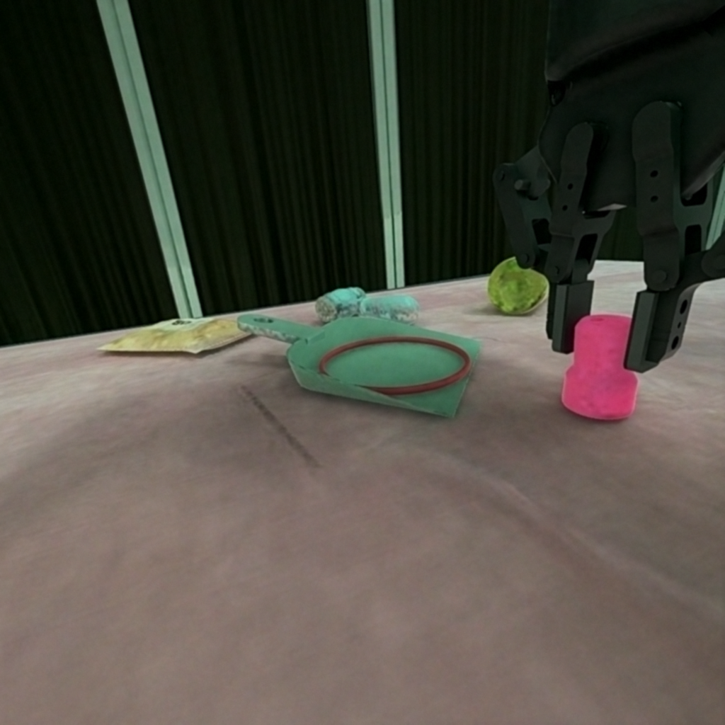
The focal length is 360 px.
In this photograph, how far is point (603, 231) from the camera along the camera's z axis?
0.18m

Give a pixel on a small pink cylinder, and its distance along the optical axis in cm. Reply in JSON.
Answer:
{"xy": [599, 353], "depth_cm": 17.4}

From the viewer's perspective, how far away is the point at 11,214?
32.89 inches

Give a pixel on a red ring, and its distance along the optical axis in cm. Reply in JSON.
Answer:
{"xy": [442, 381], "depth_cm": 22.9}

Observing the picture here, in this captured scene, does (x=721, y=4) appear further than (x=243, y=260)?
No

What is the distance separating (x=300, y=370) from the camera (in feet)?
0.78

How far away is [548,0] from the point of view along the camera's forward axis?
0.83 meters

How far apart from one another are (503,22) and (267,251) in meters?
0.78

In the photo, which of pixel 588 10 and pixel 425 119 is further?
pixel 425 119

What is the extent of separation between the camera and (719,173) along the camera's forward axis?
1.02 metres

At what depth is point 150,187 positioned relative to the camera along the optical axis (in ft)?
2.76

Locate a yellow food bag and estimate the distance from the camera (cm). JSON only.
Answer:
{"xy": [219, 330], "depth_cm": 37.7}

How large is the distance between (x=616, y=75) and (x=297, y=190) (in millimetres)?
880

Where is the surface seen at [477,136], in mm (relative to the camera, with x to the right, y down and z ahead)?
(294, -577, 914)

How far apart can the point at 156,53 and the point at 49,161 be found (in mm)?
340

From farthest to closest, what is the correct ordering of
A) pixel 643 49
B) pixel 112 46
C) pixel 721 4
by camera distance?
pixel 112 46 > pixel 643 49 > pixel 721 4

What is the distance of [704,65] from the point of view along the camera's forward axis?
122 mm

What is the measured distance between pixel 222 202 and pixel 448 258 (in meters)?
0.61

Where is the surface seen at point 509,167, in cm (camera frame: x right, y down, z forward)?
(7.9, -10.5, 19.2)

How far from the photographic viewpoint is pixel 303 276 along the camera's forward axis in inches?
38.79
